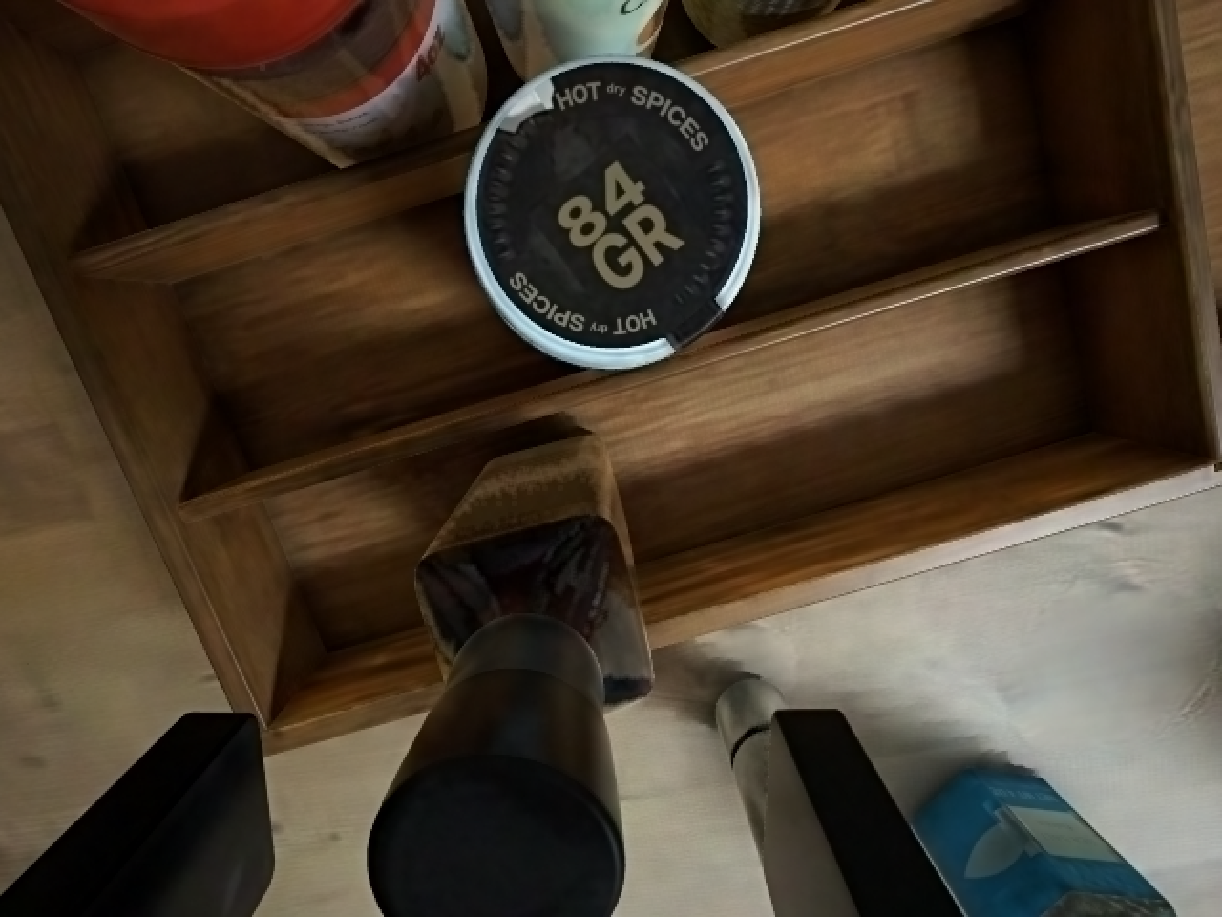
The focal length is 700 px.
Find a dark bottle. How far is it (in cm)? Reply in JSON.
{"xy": [560, 597], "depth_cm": 11.3}
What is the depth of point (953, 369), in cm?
21.3
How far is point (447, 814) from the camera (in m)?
0.07
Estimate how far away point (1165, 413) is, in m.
0.19
